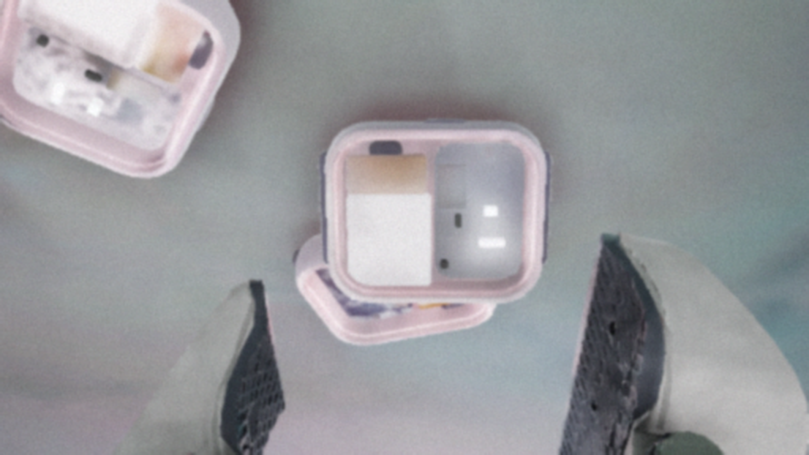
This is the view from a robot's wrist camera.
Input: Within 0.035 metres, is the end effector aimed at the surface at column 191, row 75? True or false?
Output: False.
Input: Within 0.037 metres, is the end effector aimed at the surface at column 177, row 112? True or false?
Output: False.
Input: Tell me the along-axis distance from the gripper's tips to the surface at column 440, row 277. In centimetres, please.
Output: 1.3 centimetres.
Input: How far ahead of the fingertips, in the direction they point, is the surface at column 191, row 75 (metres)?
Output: 0.023 metres.
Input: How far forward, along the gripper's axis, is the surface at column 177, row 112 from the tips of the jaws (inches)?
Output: 0.9 inches.
